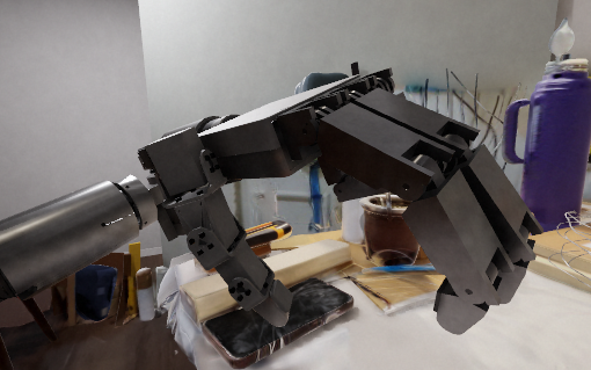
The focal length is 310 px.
the black phone seen at (x=316, y=307) depth value	34.4 centimetres
measured distance the black phone seen at (x=316, y=307) to the blue pen seen at (x=394, y=270)	14.8 centimetres
sensor-to-purple thermos seen at (x=555, y=176) distance	55.4 centimetres
measured depth of point (x=16, y=258)	24.0 centimetres
the blue pen seen at (x=394, y=270) depth value	43.5 centimetres
